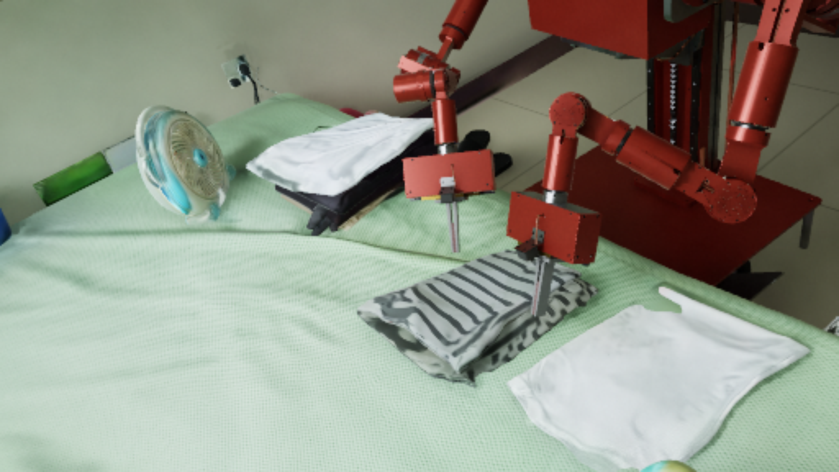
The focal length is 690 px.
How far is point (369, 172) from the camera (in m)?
1.460
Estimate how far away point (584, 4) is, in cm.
127.9
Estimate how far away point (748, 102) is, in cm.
98.2
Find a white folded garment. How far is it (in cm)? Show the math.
Position in the image: (307, 164)
Endpoints: (266, 180), (422, 133)
Size in the image = √((422 - 266)² + (180 - 133)²) = 163 px
Actual size ≈ 35.2 cm
Distance = focal length × actual size / size in the image = 690 × 35.2 / 163 = 149.0 cm
